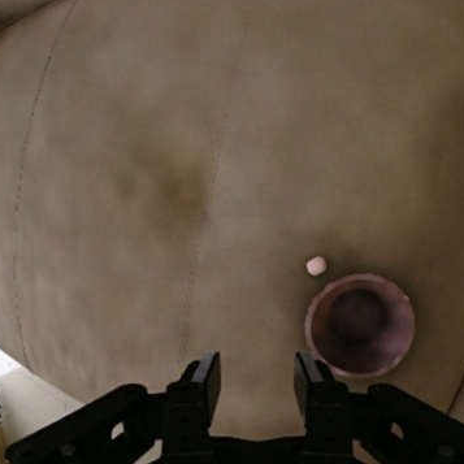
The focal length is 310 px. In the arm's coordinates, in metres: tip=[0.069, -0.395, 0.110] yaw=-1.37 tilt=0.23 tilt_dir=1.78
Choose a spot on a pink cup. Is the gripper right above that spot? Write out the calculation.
Pink cup: pixel (374, 342)
Spot straight below the gripper: (290, 313)
Error right in the image: about 0.074 m
Error up in the image: about -0.020 m
Image right, in the arm's axes = (cos(yaw), sin(yaw)) = (cos(-1.37), sin(-1.37)) = (0.199, -0.980)
Image up, in the arm's axes = (-sin(yaw), cos(yaw)) = (0.980, 0.199)
Move = error right * image right + error up * image up = 0.074 * (0.199, -0.980) + (-0.020) * (0.980, 0.199) = (-0.005, -0.076) m
Target = tip + move = (0.069, -0.395) + (-0.005, -0.076) = (0.064, -0.471) m
Distance to move = sqrt((-0.005)^2 + (-0.076)^2) = 0.076 m
Lined up (within 0.02 m)? 0.076 >= 0.02, so no
